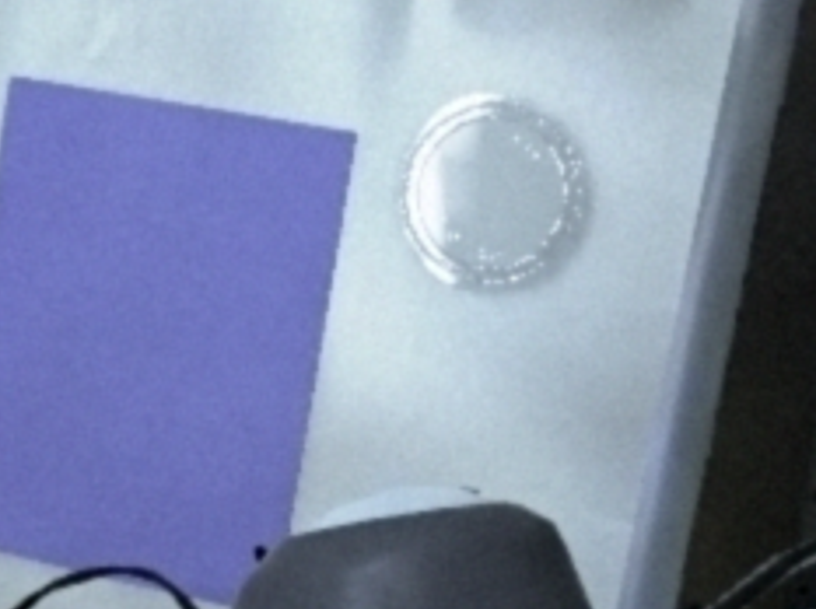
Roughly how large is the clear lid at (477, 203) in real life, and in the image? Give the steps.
Real span ≈ 12.3 cm
Edge pixels: (420, 261), (560, 122)
Apparent span = sqrt((560 - 420)^2 + (261 - 122)^2) = 197 px
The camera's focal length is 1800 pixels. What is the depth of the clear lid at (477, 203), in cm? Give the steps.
Distance from the camera = focal length * real span / apparent span = 1800 * 12.3 / 197 = 112.4 cm
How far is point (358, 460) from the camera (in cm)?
118.7
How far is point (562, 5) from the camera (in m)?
1.134
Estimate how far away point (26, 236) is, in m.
1.259
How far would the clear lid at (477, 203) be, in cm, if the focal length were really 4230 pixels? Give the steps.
Distance from the camera = focal length * real span / apparent span = 4230 * 12.3 / 197 = 264.1 cm
